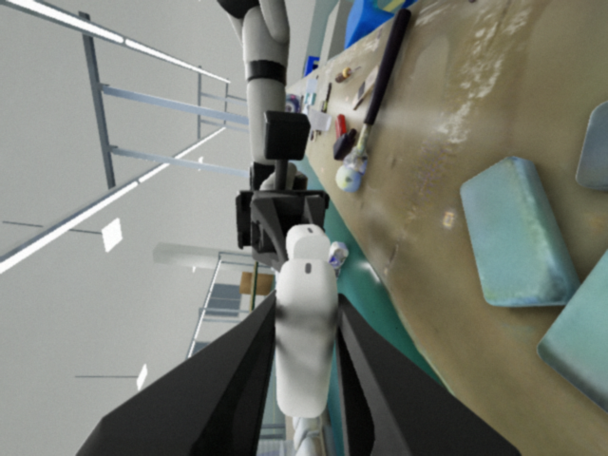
Euclidean distance to the pale blue sponge at column 528, row 266 from fingertips:
11.9 cm
L/R of the black handled mallet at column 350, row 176 w.r.t. gripper:
Right
forward distance from the gripper tips along the tool axis to the black handled mallet:
27.9 cm
